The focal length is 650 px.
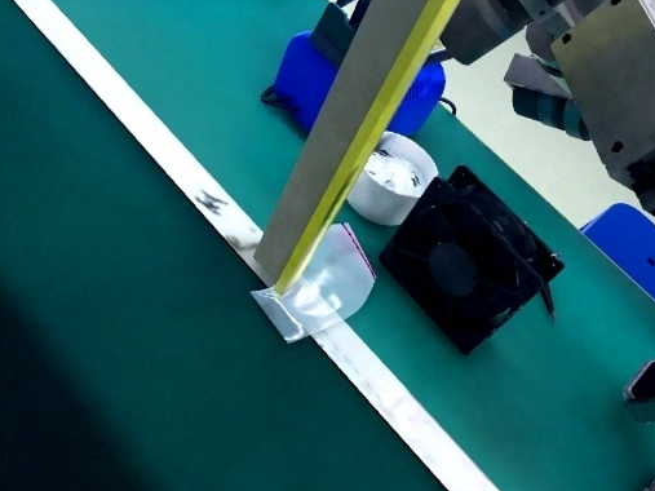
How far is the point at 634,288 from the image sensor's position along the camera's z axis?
2.416 ft

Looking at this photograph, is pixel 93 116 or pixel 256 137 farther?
pixel 256 137

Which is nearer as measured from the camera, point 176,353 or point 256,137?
point 176,353

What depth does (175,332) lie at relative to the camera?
497 mm

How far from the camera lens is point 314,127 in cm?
45.0

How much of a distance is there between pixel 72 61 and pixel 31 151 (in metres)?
0.128

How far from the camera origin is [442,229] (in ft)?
1.883

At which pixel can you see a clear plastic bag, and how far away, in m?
[296,313], 0.536 m

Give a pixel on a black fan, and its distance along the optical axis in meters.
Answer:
(463, 238), 0.556 meters

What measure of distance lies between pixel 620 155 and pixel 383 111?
0.151 metres

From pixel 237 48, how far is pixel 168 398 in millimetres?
436

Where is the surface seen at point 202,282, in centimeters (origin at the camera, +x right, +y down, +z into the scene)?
(-10.3, 3.0, 53.4)

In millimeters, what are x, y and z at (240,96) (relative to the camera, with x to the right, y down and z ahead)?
(-93, -159, 693)

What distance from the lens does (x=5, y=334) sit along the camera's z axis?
45.0 centimetres

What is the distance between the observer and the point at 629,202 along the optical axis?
7.459ft

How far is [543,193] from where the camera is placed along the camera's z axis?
2.116 m

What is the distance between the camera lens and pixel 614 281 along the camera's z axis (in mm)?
731

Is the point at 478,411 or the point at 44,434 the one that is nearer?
the point at 44,434

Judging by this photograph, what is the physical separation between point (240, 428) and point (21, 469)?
144mm
